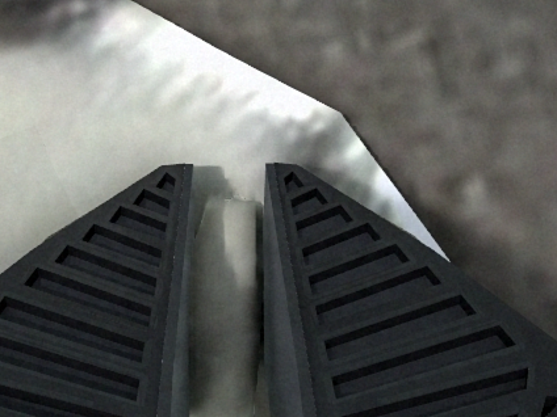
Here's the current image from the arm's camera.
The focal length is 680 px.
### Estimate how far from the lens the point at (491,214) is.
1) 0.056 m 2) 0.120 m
2) 0.120 m

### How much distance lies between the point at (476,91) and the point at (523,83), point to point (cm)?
0.8 cm

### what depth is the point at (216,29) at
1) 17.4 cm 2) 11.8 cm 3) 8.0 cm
2) 11.8 cm

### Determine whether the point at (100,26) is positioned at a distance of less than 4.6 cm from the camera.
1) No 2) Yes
1) No

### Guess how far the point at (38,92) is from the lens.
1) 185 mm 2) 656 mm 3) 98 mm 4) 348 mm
3) 98 mm

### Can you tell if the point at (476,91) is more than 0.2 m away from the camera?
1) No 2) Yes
1) No

